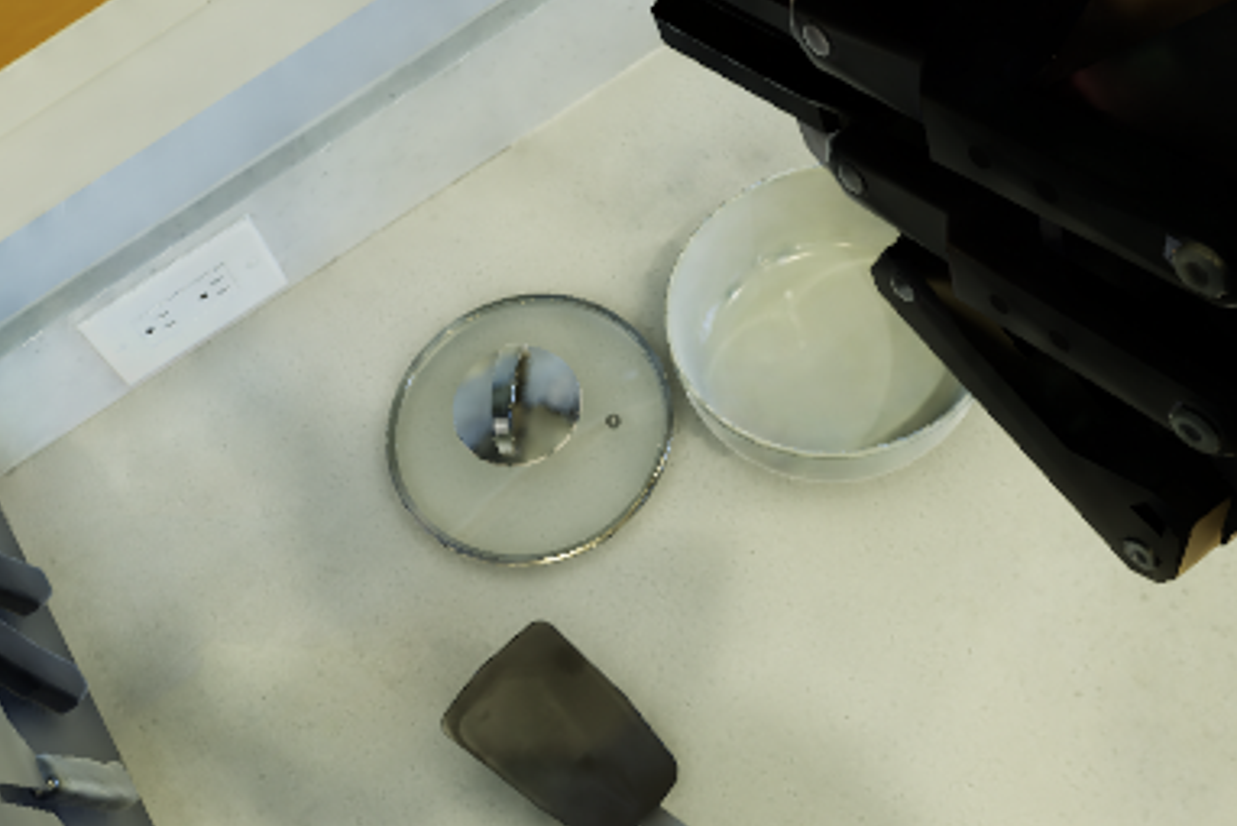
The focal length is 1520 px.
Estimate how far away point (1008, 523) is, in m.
0.824
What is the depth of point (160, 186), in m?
0.880
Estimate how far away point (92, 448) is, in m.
0.978
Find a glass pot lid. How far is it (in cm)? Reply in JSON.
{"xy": [561, 419], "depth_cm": 87.5}
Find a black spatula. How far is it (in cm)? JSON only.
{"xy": [597, 736], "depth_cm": 80.6}
